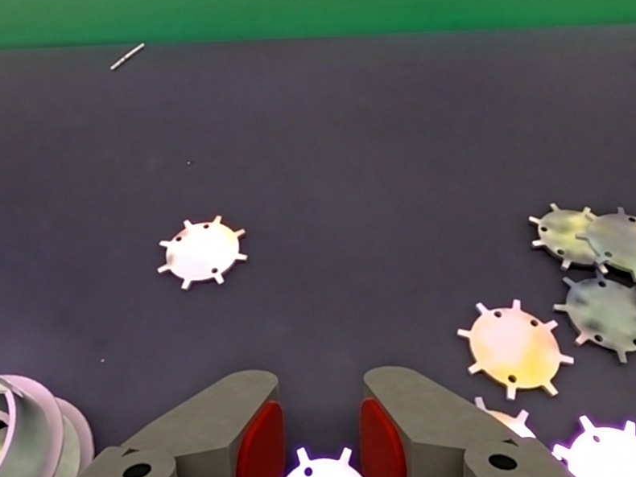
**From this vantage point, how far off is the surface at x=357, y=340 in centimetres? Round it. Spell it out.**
eighteen centimetres

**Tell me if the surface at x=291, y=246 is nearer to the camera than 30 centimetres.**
yes

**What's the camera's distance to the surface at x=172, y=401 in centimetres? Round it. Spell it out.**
seventeen centimetres

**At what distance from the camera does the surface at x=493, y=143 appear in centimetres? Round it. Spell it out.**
twenty-six centimetres

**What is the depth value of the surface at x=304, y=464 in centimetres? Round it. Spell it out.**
fifteen centimetres

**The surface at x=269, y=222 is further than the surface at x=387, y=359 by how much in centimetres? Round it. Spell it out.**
five centimetres

